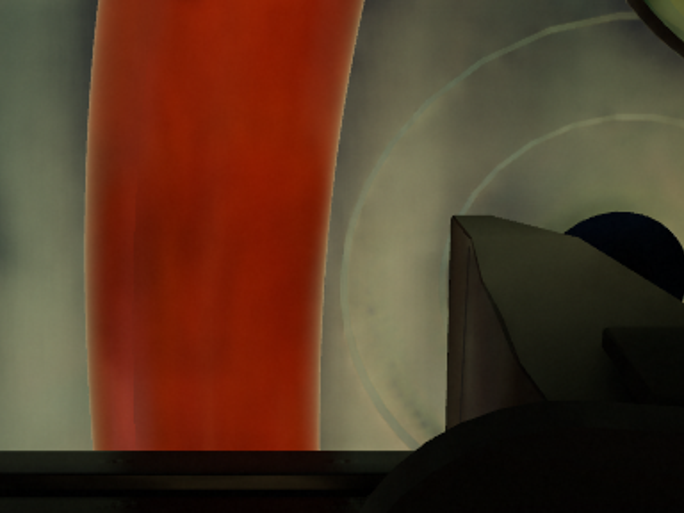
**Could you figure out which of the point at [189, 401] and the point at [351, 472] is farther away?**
the point at [189, 401]

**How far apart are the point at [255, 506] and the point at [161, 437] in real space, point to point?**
38 mm

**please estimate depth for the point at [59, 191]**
126 mm

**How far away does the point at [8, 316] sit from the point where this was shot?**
131 mm

